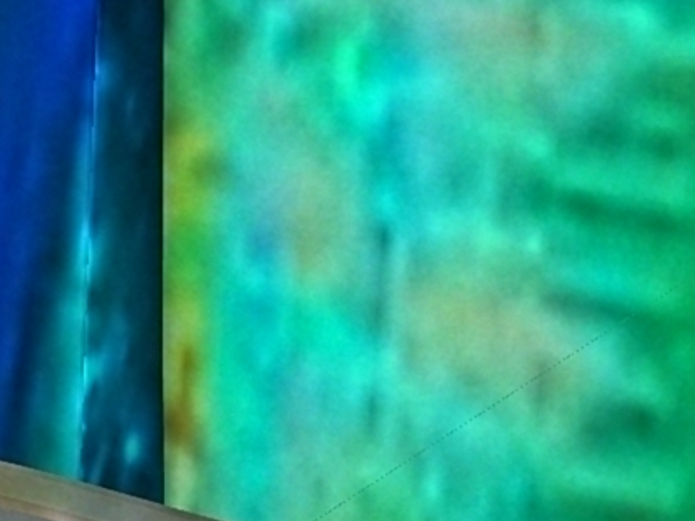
Give me the range from the camera to the point at column 174, row 482.

Looks like 42.2 centimeters.

Give me the range from the camera to the point at column 245, row 319.

Looks like 41.4 centimeters.

Give me the range from the camera to the point at column 570, row 0.

Looks like 38.7 centimeters.

Give me the range from the camera to the point at column 595, row 464.

Looks like 39.5 centimeters.

